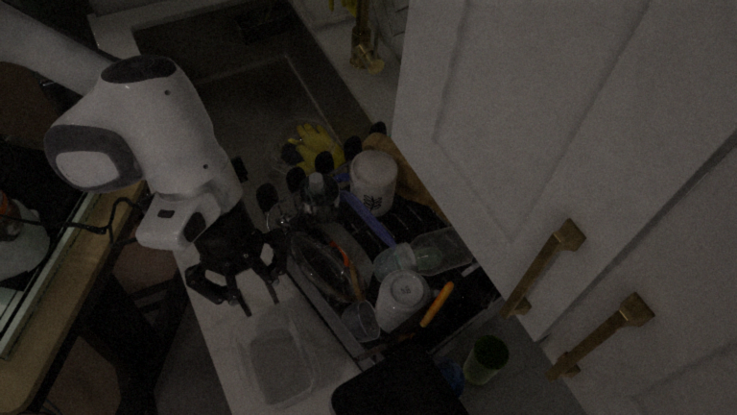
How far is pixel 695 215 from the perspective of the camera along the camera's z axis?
30.2 centimetres

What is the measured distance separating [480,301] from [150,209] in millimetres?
495

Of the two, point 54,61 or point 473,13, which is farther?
point 54,61

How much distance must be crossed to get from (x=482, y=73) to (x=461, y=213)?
16.9cm

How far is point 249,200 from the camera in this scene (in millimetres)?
1317

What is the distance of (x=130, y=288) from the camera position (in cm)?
191.3

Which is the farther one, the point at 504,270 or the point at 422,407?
the point at 422,407

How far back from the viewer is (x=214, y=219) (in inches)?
23.01

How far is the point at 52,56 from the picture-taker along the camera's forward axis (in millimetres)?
607

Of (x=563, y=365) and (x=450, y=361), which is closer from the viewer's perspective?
(x=563, y=365)

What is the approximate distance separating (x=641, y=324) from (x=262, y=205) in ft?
2.16

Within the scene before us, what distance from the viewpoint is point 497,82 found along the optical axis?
426mm

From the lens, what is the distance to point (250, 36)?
1421mm

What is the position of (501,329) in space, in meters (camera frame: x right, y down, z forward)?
(0.232, 0.214, 0.919)

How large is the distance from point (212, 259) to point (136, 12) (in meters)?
0.96

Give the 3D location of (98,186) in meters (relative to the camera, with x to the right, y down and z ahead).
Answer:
(-0.285, -0.022, 0.556)

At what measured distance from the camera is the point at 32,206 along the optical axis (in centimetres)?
115.0
